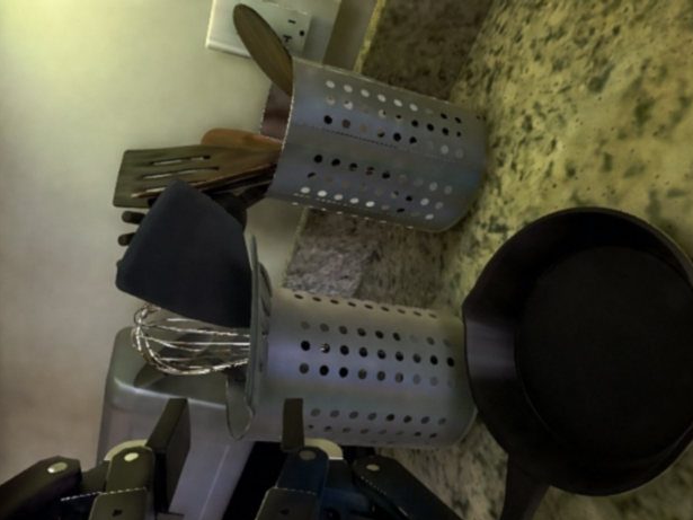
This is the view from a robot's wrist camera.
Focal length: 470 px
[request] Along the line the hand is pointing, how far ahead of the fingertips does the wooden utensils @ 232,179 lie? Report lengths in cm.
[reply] About 19.2 centimeters
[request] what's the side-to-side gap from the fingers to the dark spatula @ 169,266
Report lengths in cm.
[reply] 5.5 centimeters to the left
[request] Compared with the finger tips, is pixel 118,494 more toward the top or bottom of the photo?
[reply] Bottom
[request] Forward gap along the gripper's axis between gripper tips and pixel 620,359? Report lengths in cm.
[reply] About 8.3 centimeters
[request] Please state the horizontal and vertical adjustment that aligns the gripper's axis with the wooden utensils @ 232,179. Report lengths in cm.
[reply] 2.2 centimeters to the left; 9.5 centimeters up
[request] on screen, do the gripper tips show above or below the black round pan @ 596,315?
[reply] Below
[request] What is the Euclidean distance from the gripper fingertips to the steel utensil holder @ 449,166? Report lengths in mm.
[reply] About 298 millimeters
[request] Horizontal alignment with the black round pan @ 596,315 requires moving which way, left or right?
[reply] Right
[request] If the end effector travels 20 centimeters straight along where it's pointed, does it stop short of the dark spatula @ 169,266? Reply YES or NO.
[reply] NO
